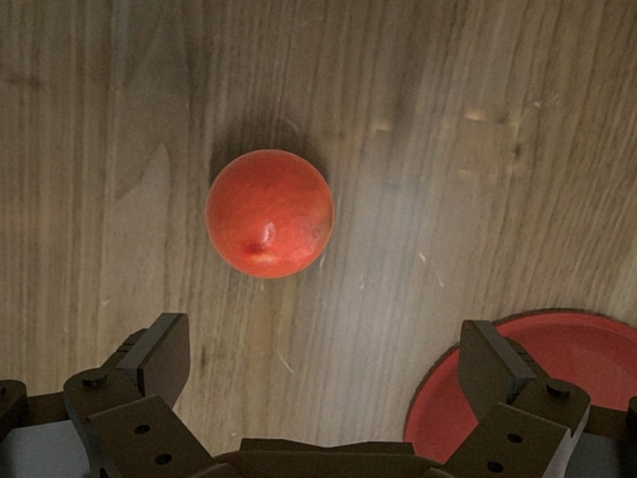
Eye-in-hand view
Let me know the depth of the round fruit at pixel column 286, row 227. -> ~19.4 cm
Pixel column 229, row 252 from pixel column 613, row 39, distance? -> ~20.6 cm
Judge whether pixel column 613, row 39 lies more than 30 cm away from the camera. Yes or no? -> No
Is pixel column 229, row 252 farther from the camera than pixel column 24, row 331, or is it the other way around? -> Pixel column 24, row 331
Could you figure out which of pixel column 558, row 369 and pixel column 304, row 450 is farther away? -> Pixel column 558, row 369
Where along the depth axis is pixel column 359, row 3, counting from the camera? -> ~22.6 cm
How far does the camera sit from pixel column 259, row 73? -> ~23.4 cm
How far is pixel column 24, row 331 away from the round fruit at pixel column 286, row 227? -> ~17.9 cm
